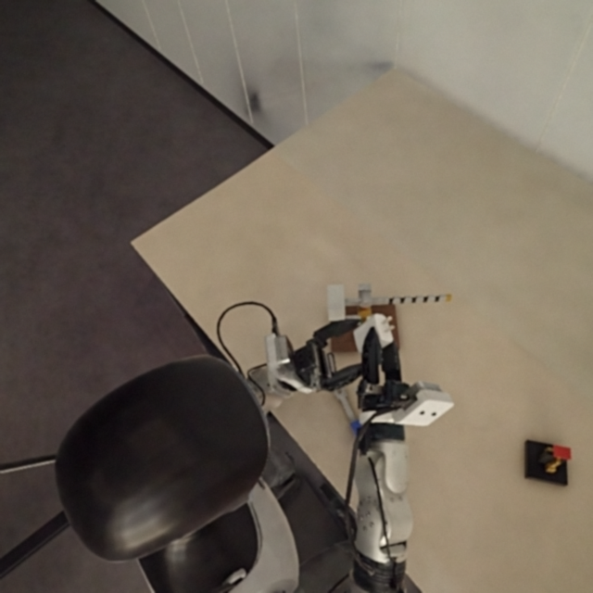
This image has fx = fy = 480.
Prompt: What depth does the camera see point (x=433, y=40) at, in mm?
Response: 1148 mm

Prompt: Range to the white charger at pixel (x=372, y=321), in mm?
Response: 641 mm

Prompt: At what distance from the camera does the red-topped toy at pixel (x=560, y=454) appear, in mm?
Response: 667 mm

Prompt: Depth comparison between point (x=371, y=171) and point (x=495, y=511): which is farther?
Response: point (x=371, y=171)

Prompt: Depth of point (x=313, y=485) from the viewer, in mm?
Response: 1490 mm

